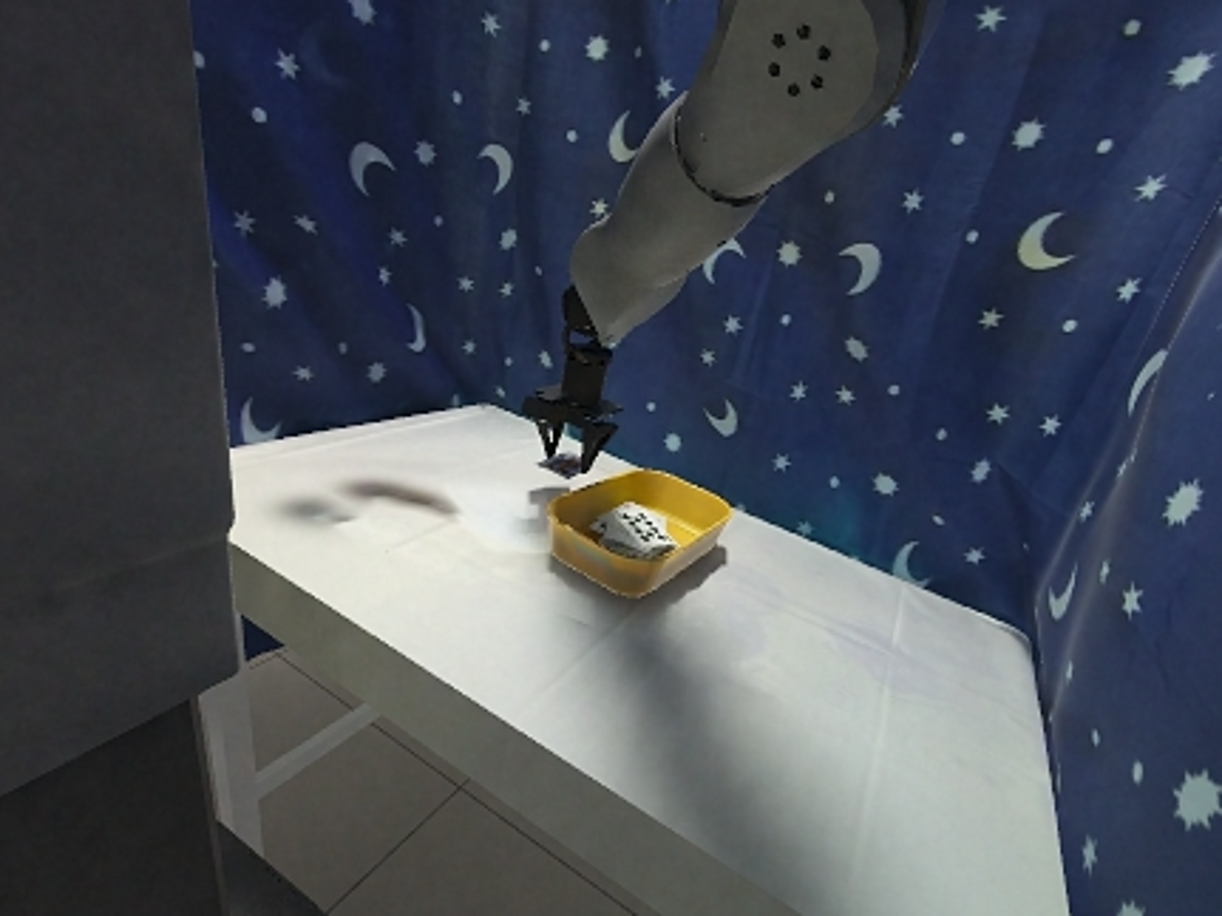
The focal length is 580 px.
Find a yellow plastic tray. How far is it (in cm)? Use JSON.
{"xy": [650, 489], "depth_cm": 86.4}
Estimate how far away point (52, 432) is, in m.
0.258
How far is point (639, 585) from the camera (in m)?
0.646
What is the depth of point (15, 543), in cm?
26.1
